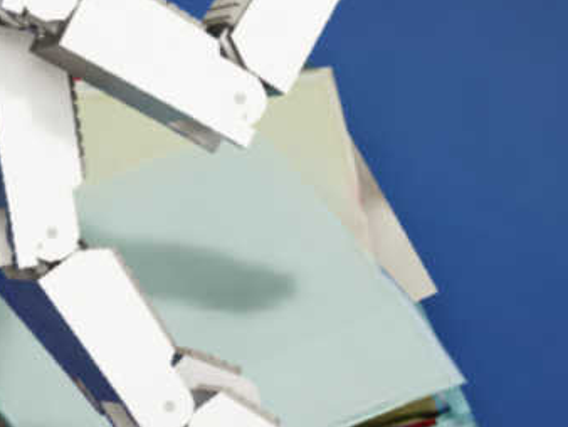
Tell me which of pixel (2, 251) and pixel (212, 160) sits nearer to the lens. Answer: pixel (2, 251)
Which is closer to the camera if you compare pixel (299, 291) and pixel (73, 175)? Answer: pixel (73, 175)
Depth-wise, pixel (242, 74) or pixel (343, 32): which comes first? Answer: pixel (242, 74)
Not the pixel distance, the real one: how far is pixel (299, 291) from pixel (212, 121)? Answer: 33.2 centimeters
Is pixel (212, 121) out past 60 centimeters from the camera? Answer: yes
